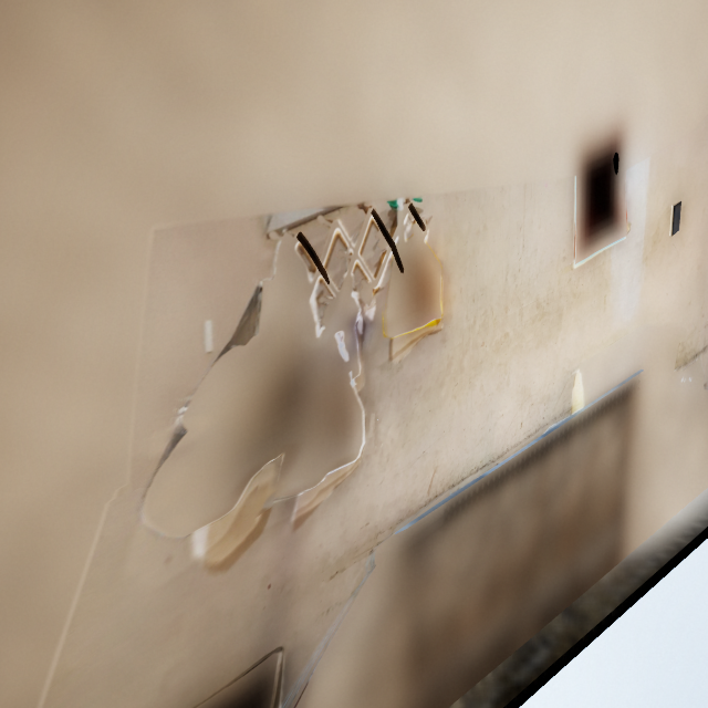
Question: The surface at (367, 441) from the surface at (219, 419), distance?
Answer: 63 cm.

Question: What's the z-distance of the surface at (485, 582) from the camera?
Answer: 459 cm.

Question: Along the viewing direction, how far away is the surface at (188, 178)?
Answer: 313 cm.

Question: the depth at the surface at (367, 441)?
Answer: 390 cm.

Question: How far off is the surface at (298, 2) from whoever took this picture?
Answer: 328 cm.

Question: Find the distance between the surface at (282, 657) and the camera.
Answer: 381 cm.

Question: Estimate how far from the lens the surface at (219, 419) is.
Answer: 339 cm.

